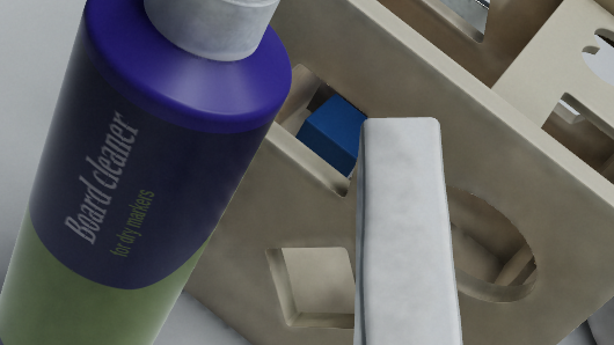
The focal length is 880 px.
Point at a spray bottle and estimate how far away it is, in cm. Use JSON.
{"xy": [81, 307], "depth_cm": 24.7}
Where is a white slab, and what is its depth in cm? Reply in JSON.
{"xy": [399, 248], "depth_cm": 11.3}
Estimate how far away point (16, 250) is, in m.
0.26
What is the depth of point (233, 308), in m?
0.33
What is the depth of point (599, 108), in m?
0.29
